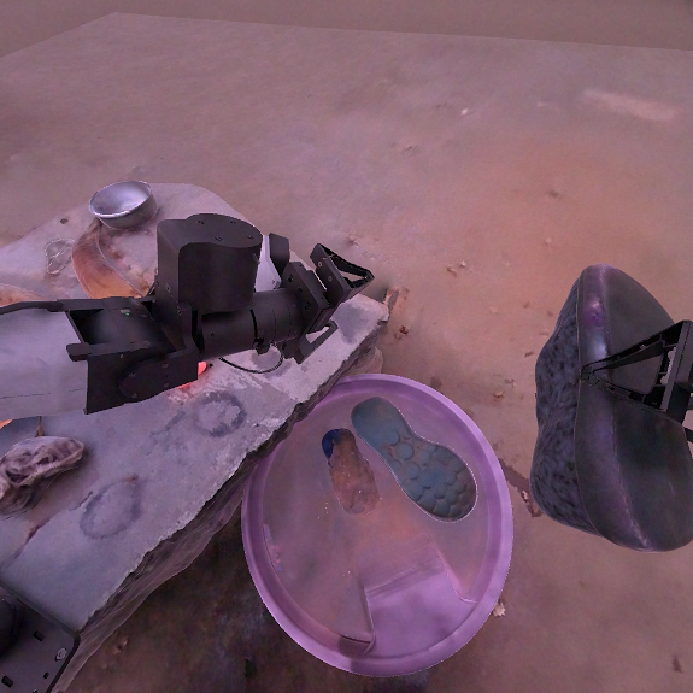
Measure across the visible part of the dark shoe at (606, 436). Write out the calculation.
Actual size ≈ 24.8 cm
Edges: (581, 272), (624, 548)
Size in the image = √((624 - 581)² + (548 - 272)²) = 279 px
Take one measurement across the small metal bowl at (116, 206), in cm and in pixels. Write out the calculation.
Actual size ≈ 13.1 cm
Edges: (98, 218), (151, 192)
Size in the image = √((151 - 98)² + (218 - 192)²) = 59 px
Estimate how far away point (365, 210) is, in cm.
126.4
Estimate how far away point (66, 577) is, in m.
0.405
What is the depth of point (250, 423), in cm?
50.2
